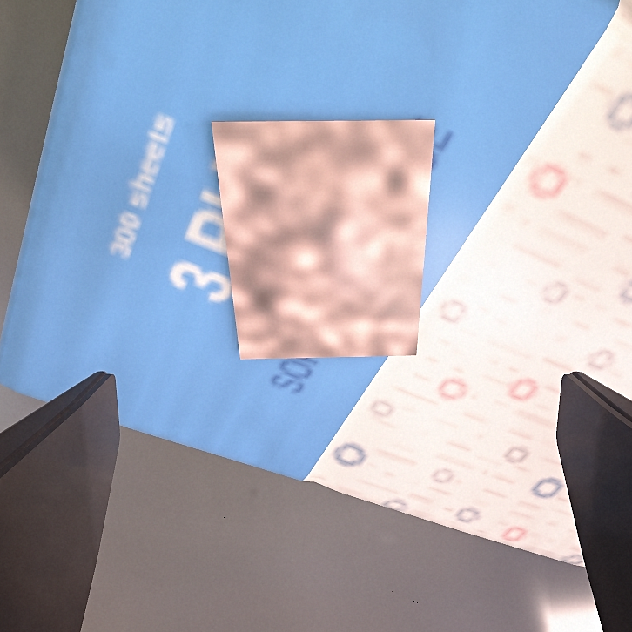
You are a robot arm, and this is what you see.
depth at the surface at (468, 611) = 381 millimetres
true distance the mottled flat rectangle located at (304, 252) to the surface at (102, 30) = 60 millimetres
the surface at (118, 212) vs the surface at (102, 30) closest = the surface at (102, 30)
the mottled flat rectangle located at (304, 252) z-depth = 139 millimetres
